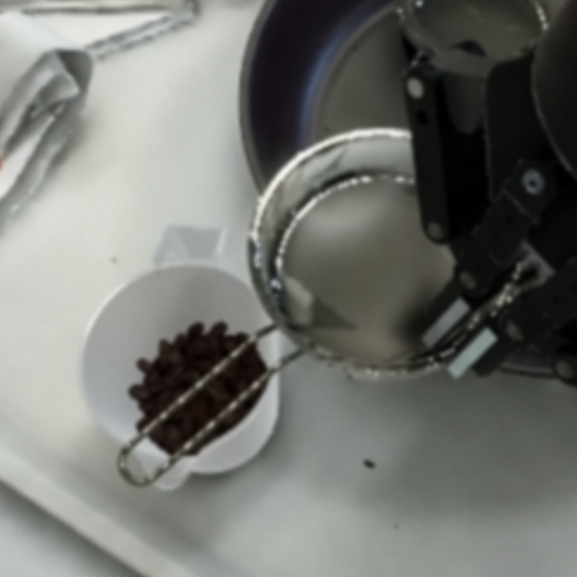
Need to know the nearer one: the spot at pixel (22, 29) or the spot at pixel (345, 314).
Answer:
The spot at pixel (345, 314)
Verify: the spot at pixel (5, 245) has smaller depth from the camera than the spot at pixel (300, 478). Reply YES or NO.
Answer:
NO
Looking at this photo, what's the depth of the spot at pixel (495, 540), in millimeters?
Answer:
376 mm
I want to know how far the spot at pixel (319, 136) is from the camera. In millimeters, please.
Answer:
461 mm
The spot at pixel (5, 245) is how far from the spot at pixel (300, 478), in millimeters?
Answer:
204 mm
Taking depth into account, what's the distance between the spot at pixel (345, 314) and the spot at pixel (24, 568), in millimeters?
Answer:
203 mm
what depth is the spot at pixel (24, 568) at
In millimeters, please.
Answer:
397 mm
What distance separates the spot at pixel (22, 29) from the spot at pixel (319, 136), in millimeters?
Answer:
169 mm
